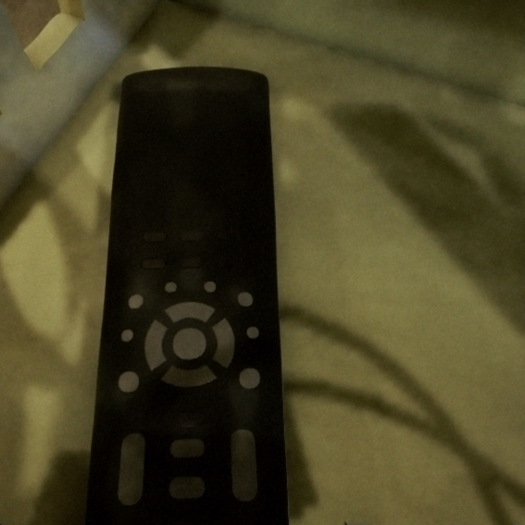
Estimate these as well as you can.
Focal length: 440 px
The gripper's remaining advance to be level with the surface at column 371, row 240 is 7 centimeters.
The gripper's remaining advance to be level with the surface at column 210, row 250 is 3 centimeters.
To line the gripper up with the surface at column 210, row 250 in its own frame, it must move 7 centimeters up.
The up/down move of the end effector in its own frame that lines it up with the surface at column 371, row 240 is 8 centimeters up.
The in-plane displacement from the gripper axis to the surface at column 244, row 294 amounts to 2 centimeters right and 6 centimeters up.
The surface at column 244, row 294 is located 7 centimeters from the end effector's fingertips.
